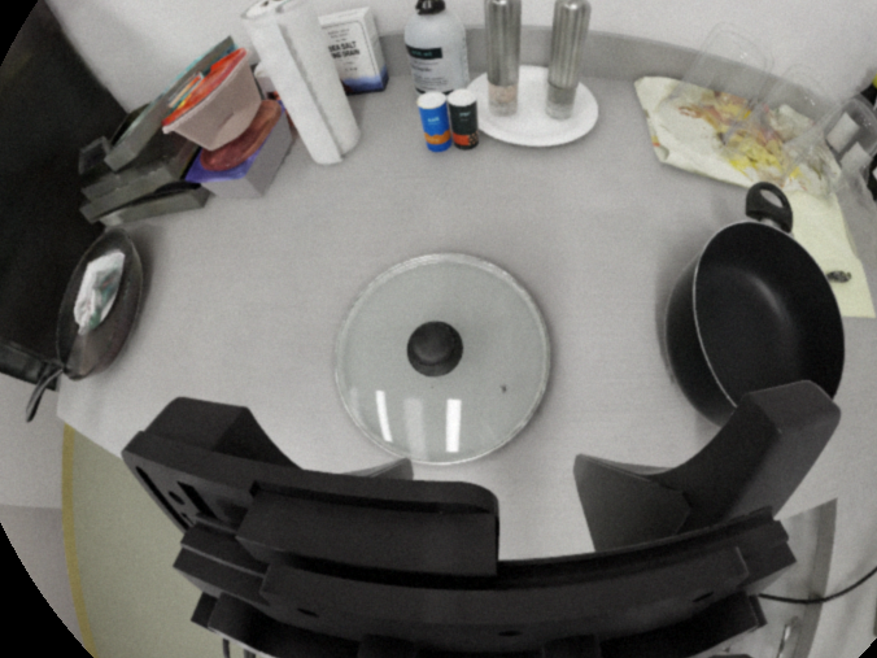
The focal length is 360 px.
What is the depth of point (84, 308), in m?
0.439
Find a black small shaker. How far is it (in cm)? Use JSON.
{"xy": [465, 118], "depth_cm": 46.4}
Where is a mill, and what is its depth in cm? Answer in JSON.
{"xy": [561, 103], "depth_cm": 50.5}
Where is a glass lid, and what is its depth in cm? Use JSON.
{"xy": [445, 332], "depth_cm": 35.7}
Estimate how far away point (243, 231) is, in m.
0.494
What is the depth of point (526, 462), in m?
0.357
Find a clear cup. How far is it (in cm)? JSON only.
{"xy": [719, 88], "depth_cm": 38.9}
